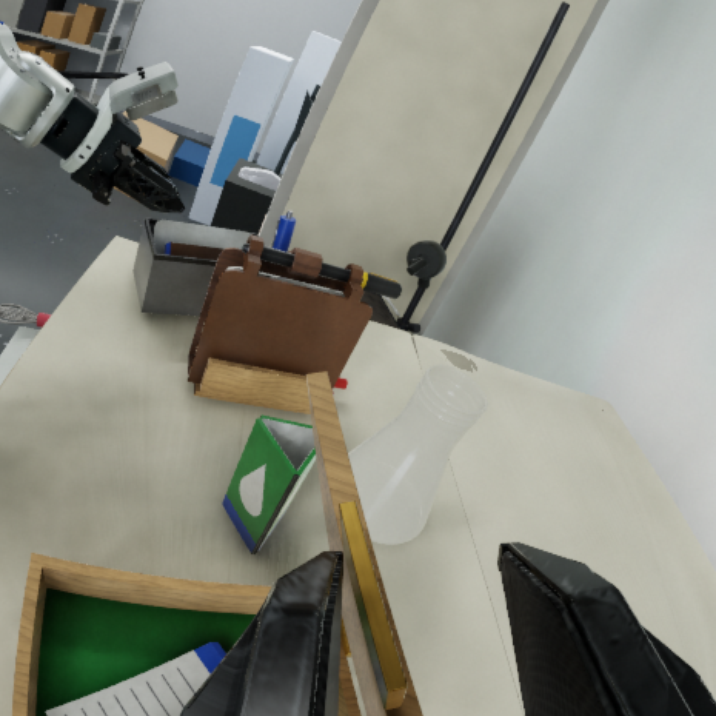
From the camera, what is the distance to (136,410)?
1.151 feet

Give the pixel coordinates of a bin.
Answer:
[170,290]

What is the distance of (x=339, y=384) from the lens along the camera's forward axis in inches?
18.16

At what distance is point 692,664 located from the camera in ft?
1.112

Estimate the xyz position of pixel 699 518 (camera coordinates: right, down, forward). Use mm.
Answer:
(468, 235, 536)

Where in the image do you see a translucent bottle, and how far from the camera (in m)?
(391, 479), 0.331 m

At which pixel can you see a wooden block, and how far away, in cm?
(219, 382), 38.7 cm

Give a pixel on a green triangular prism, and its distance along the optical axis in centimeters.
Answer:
(265, 490), 27.8 centimeters

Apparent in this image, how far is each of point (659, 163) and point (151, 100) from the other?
0.876 metres

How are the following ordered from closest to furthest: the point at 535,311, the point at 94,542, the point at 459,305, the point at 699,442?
the point at 94,542
the point at 699,442
the point at 535,311
the point at 459,305

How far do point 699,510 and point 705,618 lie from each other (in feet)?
0.600

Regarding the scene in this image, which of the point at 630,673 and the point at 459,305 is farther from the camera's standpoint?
the point at 459,305

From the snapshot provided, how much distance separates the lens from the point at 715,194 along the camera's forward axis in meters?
0.619

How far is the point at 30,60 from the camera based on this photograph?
245mm

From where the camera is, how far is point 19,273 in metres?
1.485

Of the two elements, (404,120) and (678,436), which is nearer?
(678,436)

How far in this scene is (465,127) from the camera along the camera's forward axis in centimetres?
81.1

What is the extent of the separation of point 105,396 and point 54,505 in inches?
4.27

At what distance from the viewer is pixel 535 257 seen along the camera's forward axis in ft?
3.598

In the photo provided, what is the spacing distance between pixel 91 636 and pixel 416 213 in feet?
2.865

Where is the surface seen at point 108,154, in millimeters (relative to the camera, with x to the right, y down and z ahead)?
(-194, -151, 317)
